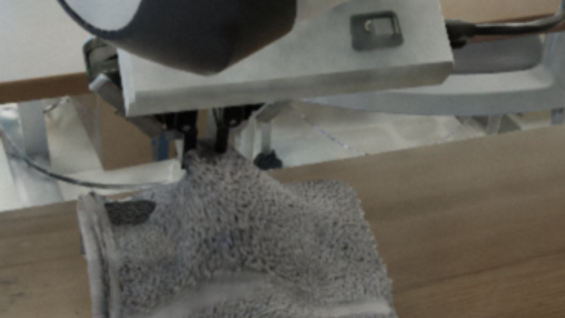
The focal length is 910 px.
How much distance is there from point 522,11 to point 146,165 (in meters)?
1.46

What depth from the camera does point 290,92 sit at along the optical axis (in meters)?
0.36

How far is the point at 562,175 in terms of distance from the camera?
0.72 m

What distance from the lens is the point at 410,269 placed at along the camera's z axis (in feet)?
2.02

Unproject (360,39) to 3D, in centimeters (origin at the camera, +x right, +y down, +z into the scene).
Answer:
(3.1, -4.8, 37.0)

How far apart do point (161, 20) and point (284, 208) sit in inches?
12.77

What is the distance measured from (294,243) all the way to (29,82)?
0.630 ft

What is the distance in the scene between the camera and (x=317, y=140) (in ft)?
7.11

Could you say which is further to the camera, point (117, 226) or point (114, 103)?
point (117, 226)

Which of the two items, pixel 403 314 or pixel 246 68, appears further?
pixel 403 314

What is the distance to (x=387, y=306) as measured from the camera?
0.54m

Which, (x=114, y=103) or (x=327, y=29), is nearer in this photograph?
(x=327, y=29)

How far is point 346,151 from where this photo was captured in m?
2.13

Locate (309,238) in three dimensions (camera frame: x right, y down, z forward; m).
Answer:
(0.016, 0.047, 0.542)

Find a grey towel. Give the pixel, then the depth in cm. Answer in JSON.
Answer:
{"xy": [290, 278], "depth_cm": 52.1}

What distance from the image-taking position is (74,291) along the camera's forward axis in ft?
1.92

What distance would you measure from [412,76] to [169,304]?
211 millimetres

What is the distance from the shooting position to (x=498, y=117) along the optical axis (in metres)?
1.90
